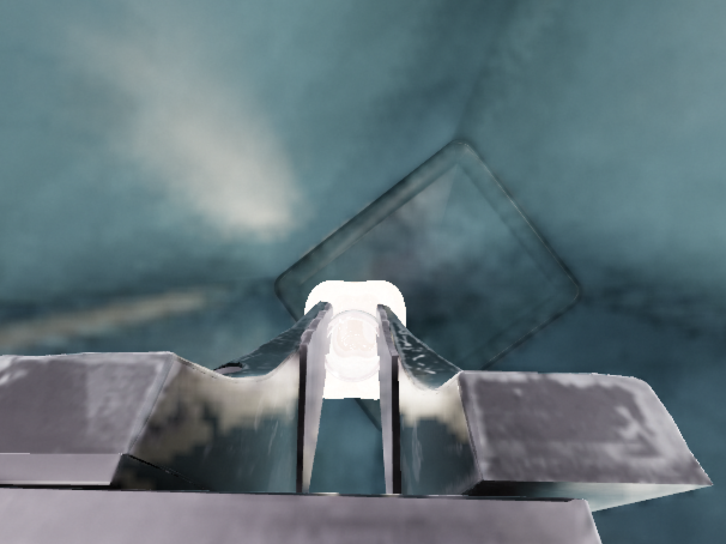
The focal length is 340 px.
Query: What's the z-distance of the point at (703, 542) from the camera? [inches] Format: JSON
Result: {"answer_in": 5.3}
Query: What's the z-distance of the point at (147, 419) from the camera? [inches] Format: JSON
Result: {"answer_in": 1.3}
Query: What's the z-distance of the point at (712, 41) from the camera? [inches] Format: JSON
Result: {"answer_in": 4.9}
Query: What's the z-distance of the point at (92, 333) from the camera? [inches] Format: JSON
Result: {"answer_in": 6.4}
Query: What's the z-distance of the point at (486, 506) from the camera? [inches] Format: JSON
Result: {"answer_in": 1.1}
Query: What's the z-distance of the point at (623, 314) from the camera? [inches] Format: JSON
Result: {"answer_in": 10.8}
